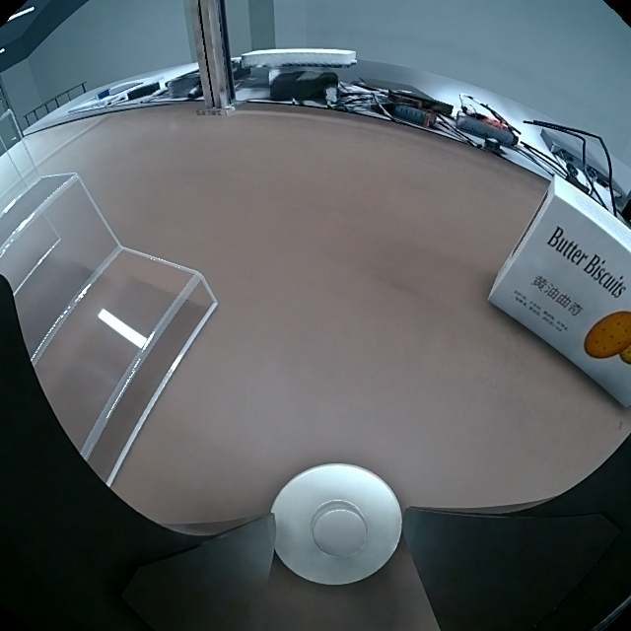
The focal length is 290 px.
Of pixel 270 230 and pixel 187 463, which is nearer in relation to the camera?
pixel 187 463

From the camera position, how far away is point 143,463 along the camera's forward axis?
124mm

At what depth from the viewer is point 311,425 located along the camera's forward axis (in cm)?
14.0

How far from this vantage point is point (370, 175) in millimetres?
269

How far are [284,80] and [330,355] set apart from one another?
0.477 meters

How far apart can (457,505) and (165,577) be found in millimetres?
143

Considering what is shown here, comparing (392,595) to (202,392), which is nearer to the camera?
(392,595)

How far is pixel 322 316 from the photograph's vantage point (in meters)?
0.176

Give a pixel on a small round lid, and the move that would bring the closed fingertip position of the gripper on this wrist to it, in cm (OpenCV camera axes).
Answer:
[352,527], offset (0.4, 0.1, -0.3)

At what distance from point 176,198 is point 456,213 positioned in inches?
10.55

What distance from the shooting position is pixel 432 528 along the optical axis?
67 millimetres

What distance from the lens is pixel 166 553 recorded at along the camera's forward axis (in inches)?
1.00

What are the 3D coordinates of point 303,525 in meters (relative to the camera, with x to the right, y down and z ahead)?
(-0.005, 0.092, 0.106)

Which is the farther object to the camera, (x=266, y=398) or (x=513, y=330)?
(x=513, y=330)

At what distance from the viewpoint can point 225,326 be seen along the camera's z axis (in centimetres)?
17.2

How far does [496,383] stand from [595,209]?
120mm

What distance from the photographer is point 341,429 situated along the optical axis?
0.139 metres

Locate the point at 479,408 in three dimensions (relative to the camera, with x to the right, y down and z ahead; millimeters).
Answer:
(92, 52, 142)
